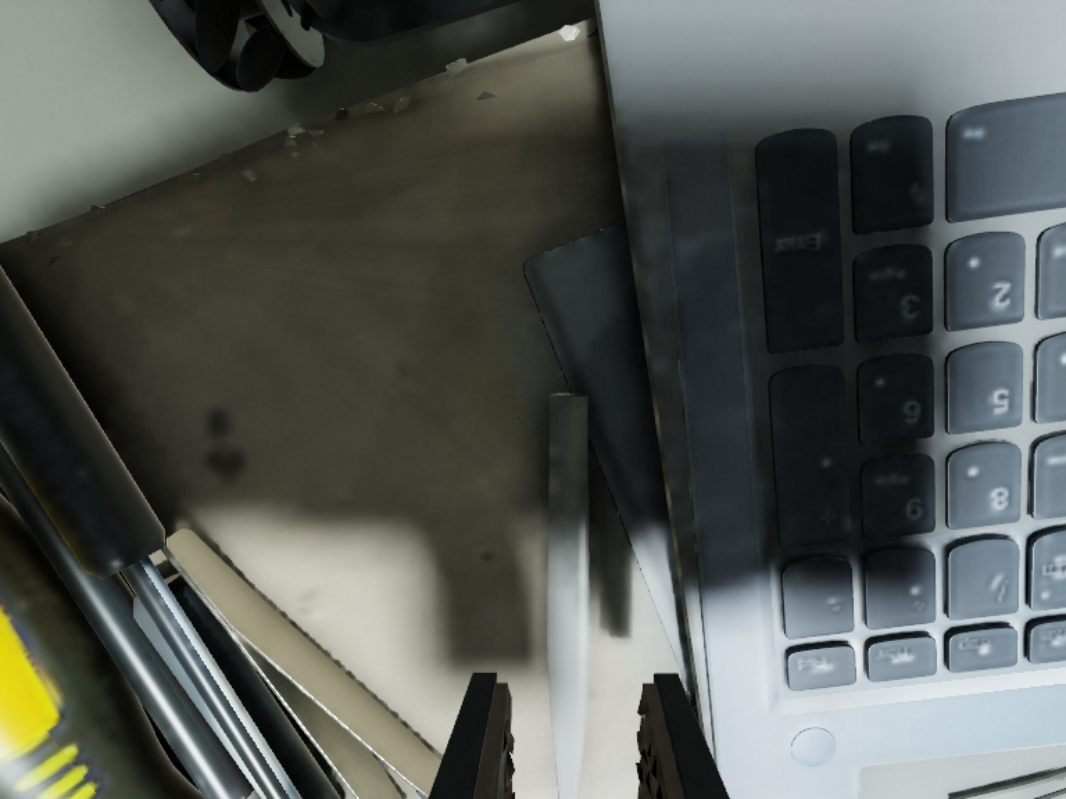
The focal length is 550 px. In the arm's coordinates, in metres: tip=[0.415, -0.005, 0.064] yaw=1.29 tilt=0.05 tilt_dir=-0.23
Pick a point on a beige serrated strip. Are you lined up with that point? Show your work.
Beige serrated strip: pixel (349, 737)
Going straight down, the gripper lands at: (572, 643)
Gap right in the image ≈ -0.052 m
Gap up in the image ≈ -0.026 m
Image right, in the arm's axes = (cos(yaw), sin(yaw)) = (cos(1.29), sin(1.29)) = (0.277, 0.961)
Image up, in the arm's axes = (-sin(yaw), cos(yaw)) = (-0.961, 0.277)
Move = gap right * image right + gap up * image up = -0.052 * (0.277, 0.961) + (-0.026) * (-0.961, 0.277) = (0.011, -0.057) m
New position = tip + move = (0.415, -0.005) + (0.011, -0.057) = (0.426, -0.062) m
Distance to move = sqrt(0.011^2 + (-0.057)^2) = 0.058 m
Lined up (within 0.02 m)? 0.058 >= 0.02, so no
